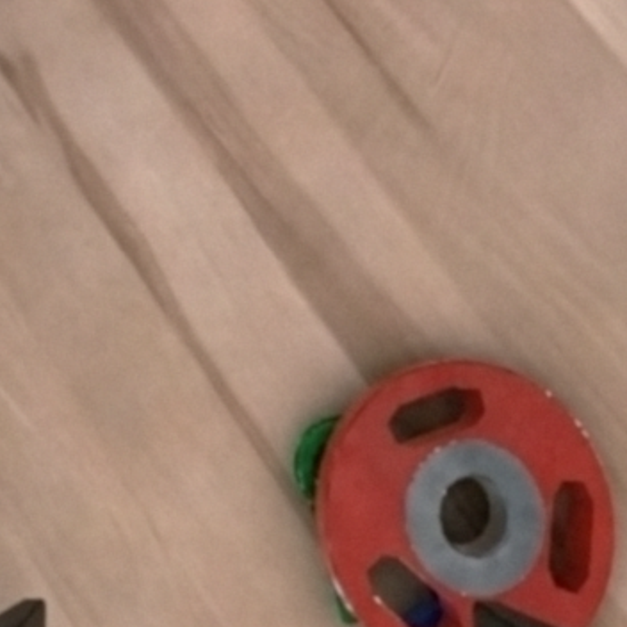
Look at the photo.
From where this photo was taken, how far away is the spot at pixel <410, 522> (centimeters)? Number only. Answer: 14.9
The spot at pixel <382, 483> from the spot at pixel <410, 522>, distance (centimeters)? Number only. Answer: 1.4
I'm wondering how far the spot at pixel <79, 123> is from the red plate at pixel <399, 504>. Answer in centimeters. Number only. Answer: 17.8
